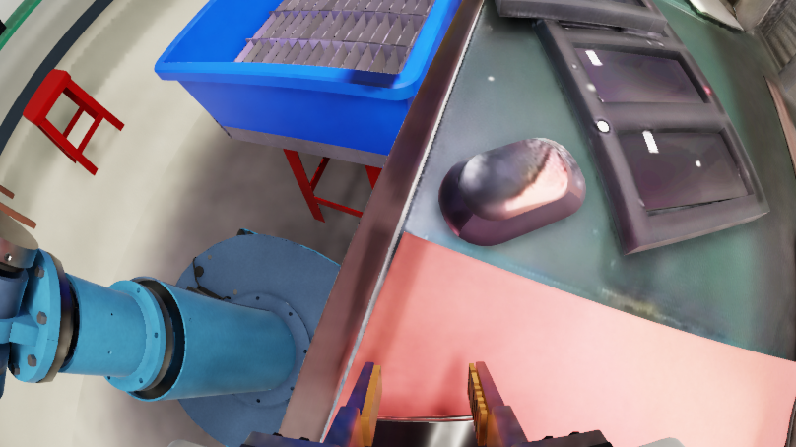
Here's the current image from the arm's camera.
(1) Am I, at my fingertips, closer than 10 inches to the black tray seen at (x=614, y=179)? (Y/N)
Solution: Y
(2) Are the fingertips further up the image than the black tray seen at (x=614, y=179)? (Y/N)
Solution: N
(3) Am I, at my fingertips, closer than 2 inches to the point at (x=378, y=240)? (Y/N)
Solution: N
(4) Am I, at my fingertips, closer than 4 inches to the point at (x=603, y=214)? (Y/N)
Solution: N
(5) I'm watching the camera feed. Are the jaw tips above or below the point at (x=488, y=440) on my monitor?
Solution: above
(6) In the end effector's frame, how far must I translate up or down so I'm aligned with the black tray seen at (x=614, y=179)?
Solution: 3.5 inches up
